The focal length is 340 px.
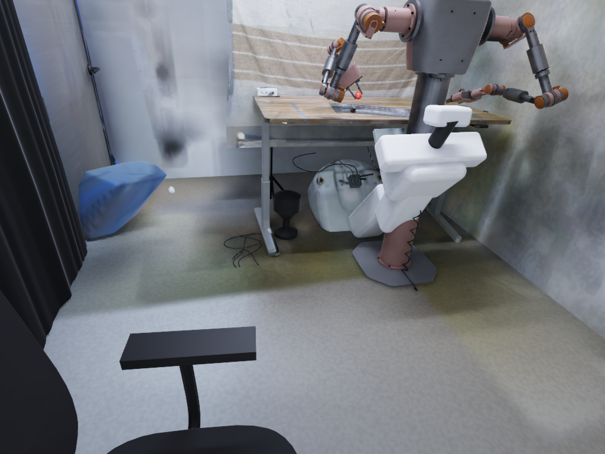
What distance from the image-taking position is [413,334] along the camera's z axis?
1.68 metres

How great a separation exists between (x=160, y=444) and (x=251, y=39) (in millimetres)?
2209

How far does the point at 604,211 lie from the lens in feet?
5.53

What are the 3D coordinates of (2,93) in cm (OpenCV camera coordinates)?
(-118.2, -52.8, 135.3)

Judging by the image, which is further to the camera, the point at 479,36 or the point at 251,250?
the point at 251,250

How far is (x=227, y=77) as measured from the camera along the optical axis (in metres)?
2.93

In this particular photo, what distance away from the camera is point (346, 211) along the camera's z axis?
2602mm

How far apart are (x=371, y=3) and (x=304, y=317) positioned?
6.638 feet

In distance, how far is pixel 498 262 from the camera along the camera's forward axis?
7.476 ft

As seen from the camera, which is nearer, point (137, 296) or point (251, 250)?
point (137, 296)

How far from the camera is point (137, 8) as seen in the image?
2.54 m

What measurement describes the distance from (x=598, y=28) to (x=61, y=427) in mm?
2491

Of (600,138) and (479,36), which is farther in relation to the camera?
(600,138)

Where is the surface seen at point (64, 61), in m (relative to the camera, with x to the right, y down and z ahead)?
(-1.469, -1.018, 2.115)

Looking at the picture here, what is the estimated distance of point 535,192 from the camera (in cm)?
204.0

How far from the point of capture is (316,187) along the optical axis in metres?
2.65

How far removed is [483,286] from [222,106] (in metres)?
2.49

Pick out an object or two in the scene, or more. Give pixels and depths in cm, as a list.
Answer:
- black bandana (399, 112): 208.7 cm
